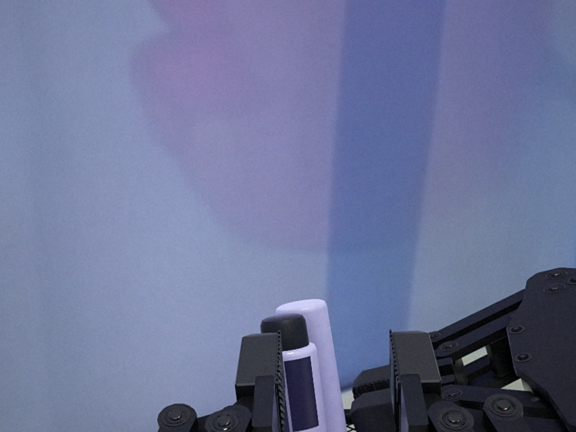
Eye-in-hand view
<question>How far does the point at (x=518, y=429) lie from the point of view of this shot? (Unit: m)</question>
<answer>0.144 metres</answer>
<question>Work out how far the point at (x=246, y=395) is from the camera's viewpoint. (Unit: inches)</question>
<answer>6.3 inches</answer>
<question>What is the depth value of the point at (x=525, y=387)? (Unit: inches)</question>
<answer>8.0 inches</answer>
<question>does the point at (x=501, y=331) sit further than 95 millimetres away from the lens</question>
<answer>yes</answer>
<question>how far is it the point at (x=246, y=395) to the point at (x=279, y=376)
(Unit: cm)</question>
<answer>0.9 centimetres</answer>
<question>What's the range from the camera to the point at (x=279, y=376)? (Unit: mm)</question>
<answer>166 millimetres</answer>
